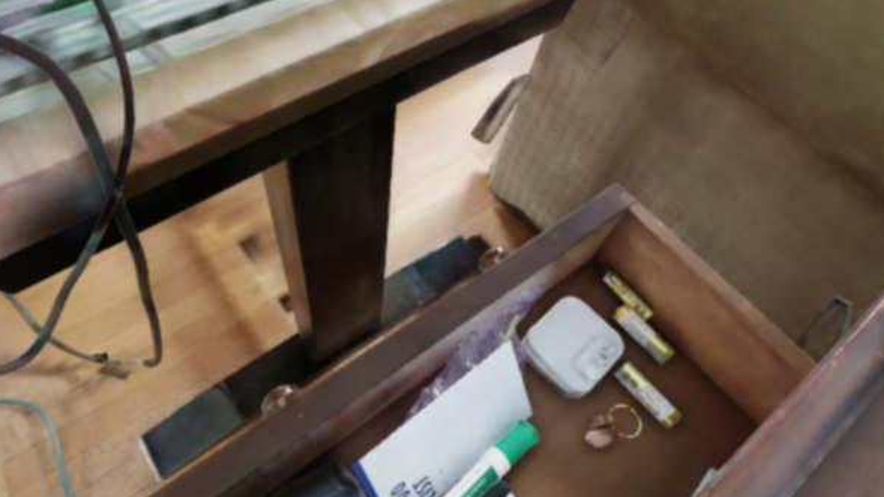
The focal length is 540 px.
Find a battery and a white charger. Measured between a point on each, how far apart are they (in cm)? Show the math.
Battery: pixel (649, 400), depth: about 38.1 cm
White charger: pixel (577, 353), depth: about 38.9 cm
Difference in the image plane: about 5.7 cm
Depth difference = 38.9 - 38.1 = 0.8 cm
Total distance = sqrt(difference in the image plane^2 + depth difference^2) = sqrt(5.7^2 + 0.8^2) = 5.8 cm
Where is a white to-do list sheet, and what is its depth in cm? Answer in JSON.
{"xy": [407, 484], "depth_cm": 33.3}
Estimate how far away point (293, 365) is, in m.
0.826
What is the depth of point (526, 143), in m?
0.952
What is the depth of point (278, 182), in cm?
45.1
